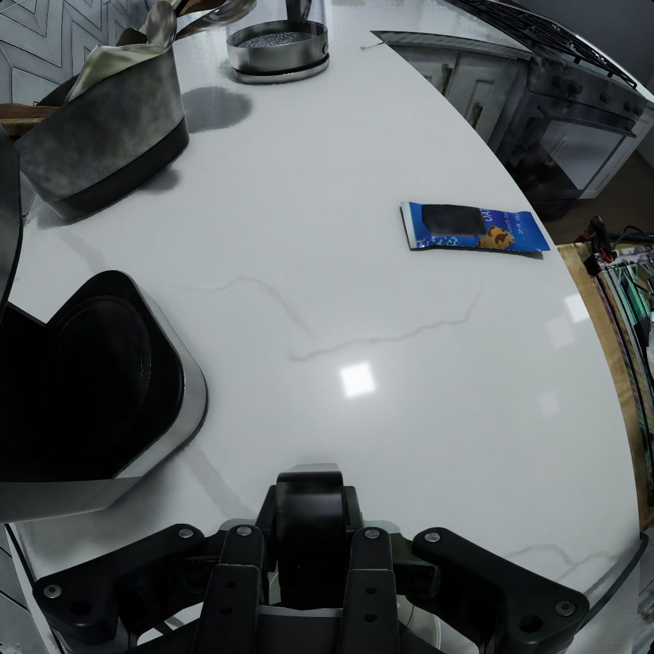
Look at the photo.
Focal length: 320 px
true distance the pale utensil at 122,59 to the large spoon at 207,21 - 5.0in
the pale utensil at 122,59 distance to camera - 6.2in
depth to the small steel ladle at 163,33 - 7.0in
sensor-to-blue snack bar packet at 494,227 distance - 9.9in
